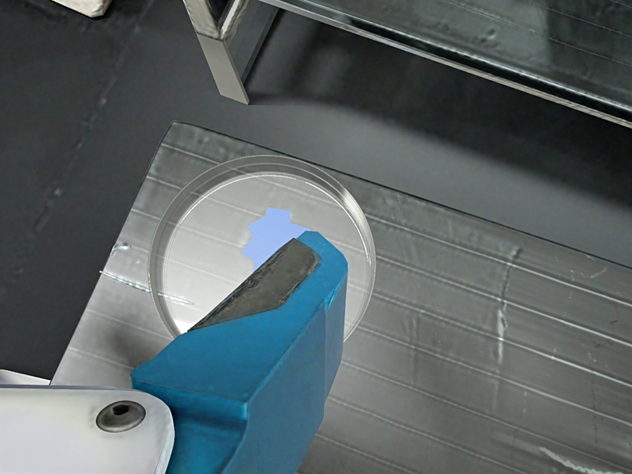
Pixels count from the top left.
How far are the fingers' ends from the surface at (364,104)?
The distance from the fingertips to the surface at (364,104) is 284 millimeters.
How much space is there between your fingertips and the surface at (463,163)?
Distance from the claw tips to the surface at (463,163) is estimated at 291 millimeters.
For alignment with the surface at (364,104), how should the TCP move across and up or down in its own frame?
The sideways and vertical offset from the gripper's axis to the surface at (364,104) is 71 millimeters right and 24 millimeters down.
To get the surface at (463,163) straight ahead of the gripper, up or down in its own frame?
To aim directly at the surface at (463,163), the end effector must shift, in its own frame, down.
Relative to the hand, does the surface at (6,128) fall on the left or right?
The lateral correction needed for the surface at (6,128) is to the left.
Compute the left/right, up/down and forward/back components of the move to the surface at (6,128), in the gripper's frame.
Using the gripper's own axes, the move from the fingertips to the surface at (6,128) is 187 millimeters left, 41 millimeters down and 251 millimeters forward.
